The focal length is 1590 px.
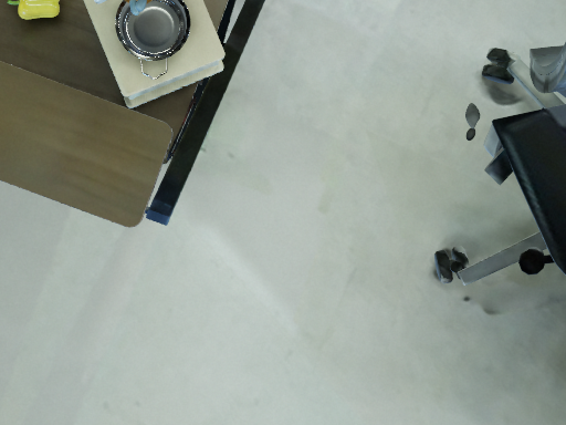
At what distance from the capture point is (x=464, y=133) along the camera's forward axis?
9.664ft

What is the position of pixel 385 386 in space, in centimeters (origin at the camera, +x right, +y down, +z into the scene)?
(18.9, 32.1, 292.7)

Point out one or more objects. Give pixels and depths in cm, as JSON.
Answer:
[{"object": "silver pot", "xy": [161, 31], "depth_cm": 212.5}]

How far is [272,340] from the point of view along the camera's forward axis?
2.92 metres

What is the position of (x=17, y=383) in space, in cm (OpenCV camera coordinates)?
(-48.9, 31.4, 290.9)

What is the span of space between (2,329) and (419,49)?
3.043 ft

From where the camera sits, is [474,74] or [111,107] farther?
[474,74]

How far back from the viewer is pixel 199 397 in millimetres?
2917

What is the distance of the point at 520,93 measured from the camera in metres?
2.95

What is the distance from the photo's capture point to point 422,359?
2930mm

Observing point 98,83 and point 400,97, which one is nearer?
point 98,83

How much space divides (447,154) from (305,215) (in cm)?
28.6

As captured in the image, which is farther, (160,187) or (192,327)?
(192,327)

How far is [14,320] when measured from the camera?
2.91 meters

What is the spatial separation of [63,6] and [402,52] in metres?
0.89

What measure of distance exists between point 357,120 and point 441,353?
0.46 m

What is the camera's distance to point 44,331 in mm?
2913

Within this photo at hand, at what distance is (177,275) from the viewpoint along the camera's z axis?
292.3 cm
